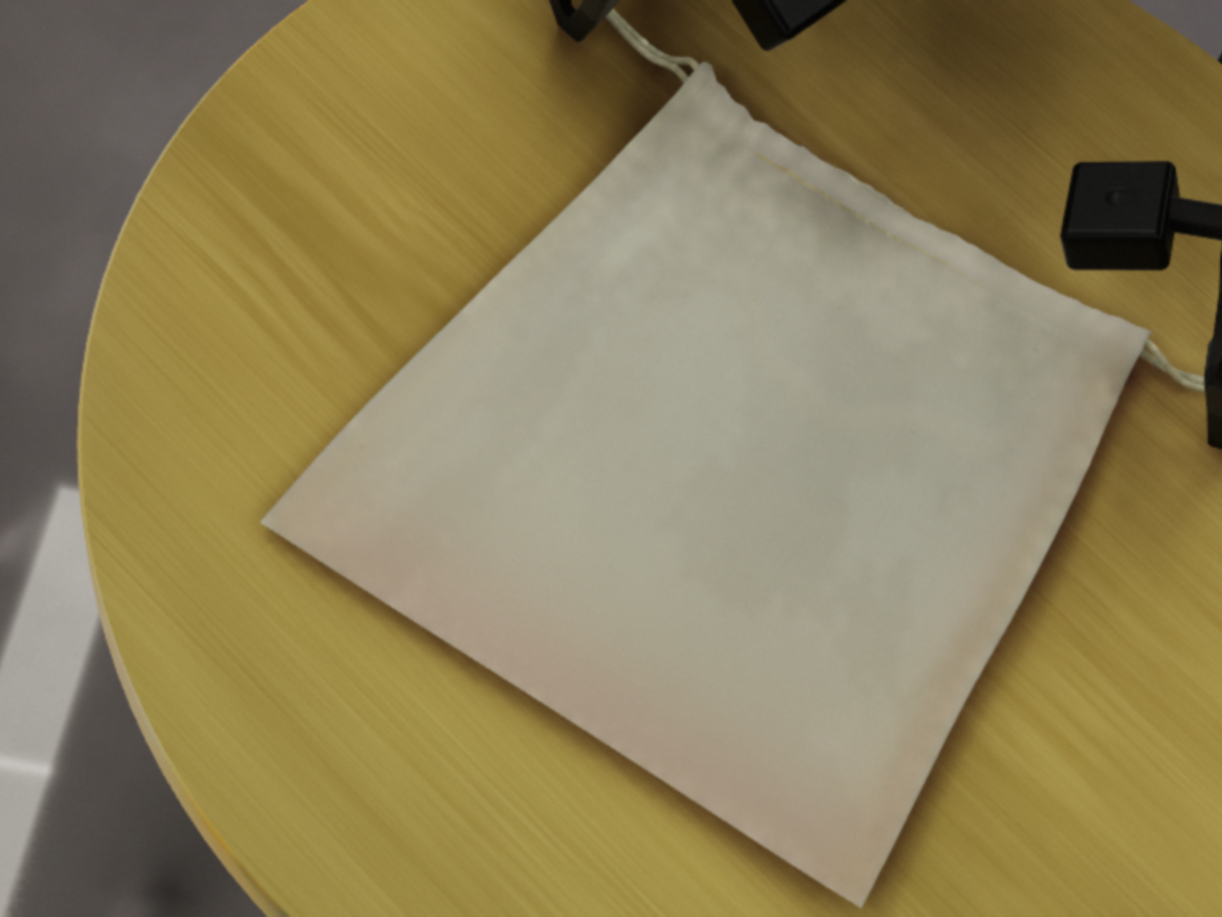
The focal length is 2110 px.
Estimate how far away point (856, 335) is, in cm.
90.3
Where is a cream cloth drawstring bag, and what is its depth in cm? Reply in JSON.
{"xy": [804, 374], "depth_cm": 88.6}
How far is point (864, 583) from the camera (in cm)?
84.3
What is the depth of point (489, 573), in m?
0.811
